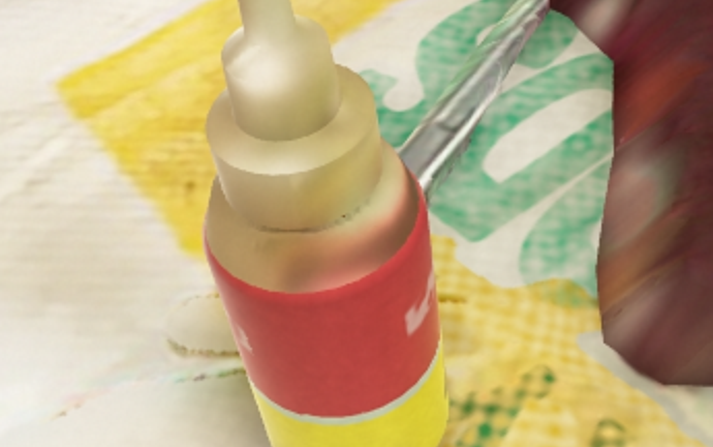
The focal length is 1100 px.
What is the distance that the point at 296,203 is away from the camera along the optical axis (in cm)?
15.5

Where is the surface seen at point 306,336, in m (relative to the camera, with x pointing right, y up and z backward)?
(-0.008, -0.017, -0.169)

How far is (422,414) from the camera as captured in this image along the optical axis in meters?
0.195

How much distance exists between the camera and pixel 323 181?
0.153m

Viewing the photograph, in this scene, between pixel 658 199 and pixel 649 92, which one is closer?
pixel 658 199

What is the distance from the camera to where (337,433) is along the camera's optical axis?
0.618ft

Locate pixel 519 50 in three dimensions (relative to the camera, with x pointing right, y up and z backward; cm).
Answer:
(4.5, 4.8, -30.6)

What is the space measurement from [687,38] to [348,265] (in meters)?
0.150

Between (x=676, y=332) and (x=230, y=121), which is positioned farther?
(x=676, y=332)

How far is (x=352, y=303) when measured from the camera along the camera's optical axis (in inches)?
6.47

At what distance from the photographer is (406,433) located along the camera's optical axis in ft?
0.638

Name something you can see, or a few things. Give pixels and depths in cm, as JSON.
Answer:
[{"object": "long spanner", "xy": [432, 164], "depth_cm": 26.7}]

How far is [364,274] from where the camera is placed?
163 mm

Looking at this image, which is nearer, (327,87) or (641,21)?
(327,87)

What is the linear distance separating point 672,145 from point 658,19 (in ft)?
0.173

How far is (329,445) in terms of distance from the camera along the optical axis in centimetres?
19.2

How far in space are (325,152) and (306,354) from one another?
0.120 ft
